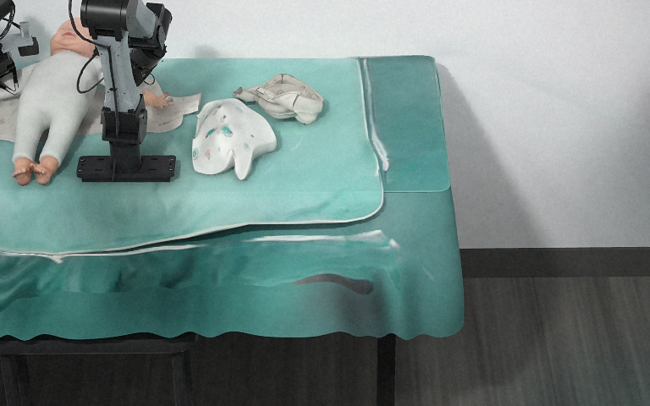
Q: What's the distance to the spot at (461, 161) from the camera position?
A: 3.99 m
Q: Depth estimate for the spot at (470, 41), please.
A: 3.81 m
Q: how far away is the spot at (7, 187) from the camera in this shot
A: 3.30 m
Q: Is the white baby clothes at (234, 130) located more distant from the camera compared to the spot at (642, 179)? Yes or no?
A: no
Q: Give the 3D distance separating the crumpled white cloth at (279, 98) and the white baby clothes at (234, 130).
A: 0.19 m
